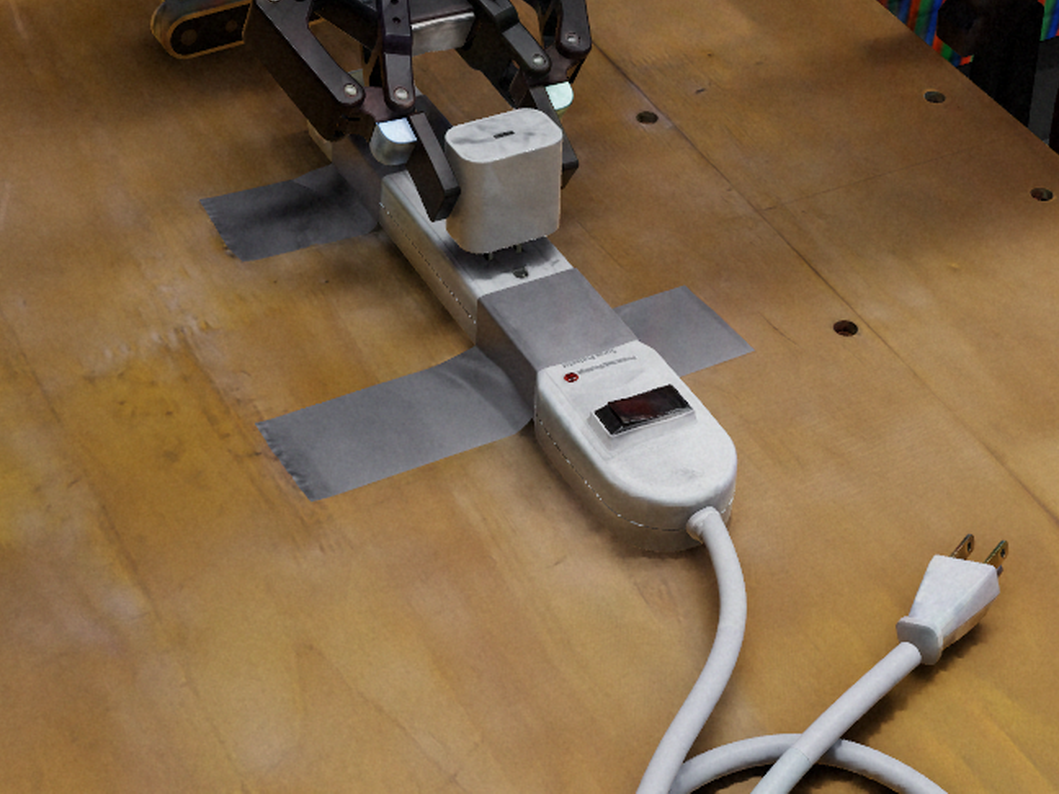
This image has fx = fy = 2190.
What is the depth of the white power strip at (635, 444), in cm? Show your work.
Actual size ~ 5.5 cm
Edge pixels: (577, 494), (694, 395)
Size in the image = sqrt((694 - 577)**2 + (494 - 395)**2) = 153 px
Depth = focal length * actual size / size in the image = 2190 * 5.5 / 153 = 78.7 cm
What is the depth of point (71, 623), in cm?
73.0
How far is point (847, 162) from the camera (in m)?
0.946
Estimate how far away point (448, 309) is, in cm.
85.7
